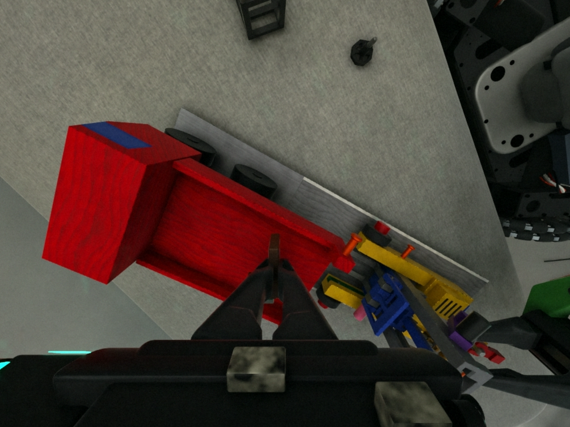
Operator: Work out how far the spot at pixel (551, 129) is from the steering wheel @ (365, 50).
Robot: 50.9 cm
Operator: How much distance separates the camera from the steering wheel @ (365, 50)?
Robot: 19.3 cm
Operator: How much distance lies between the spot at pixel (435, 19) and the spot at pixel (73, 302), point to point?
Robot: 83.5 cm
Operator: Of the spot at pixel (551, 129) and the spot at pixel (174, 292), which sits deeper in the scene?
Robot: the spot at pixel (551, 129)
Operator: distance camera the spot at pixel (228, 18)
Robot: 19.2 cm
Operator: distance camera the spot at pixel (418, 192)
Robot: 24.8 cm
